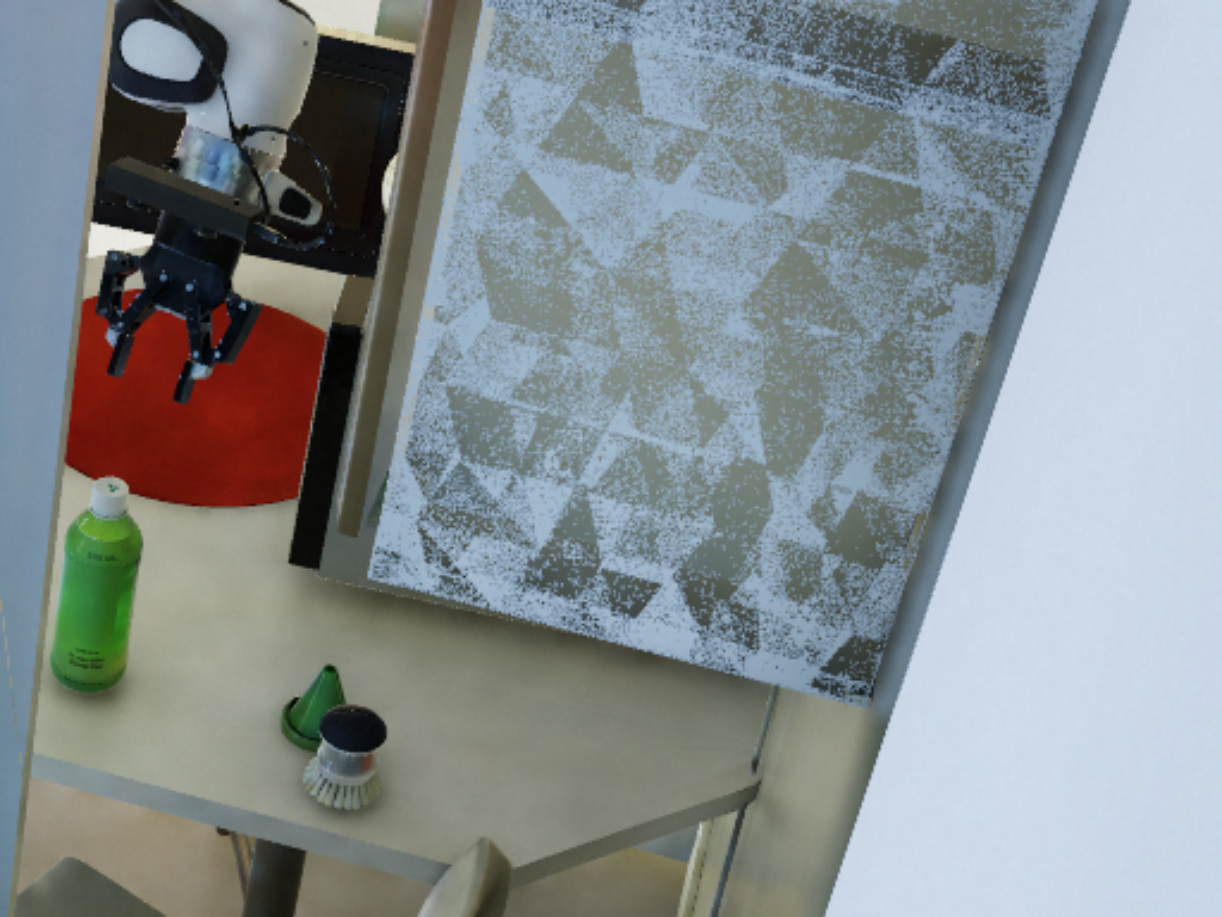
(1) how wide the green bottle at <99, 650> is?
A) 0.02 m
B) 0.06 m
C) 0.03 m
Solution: B) 0.06 m
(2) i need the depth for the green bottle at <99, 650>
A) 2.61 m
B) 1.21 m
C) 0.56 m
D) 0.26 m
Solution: A) 2.61 m
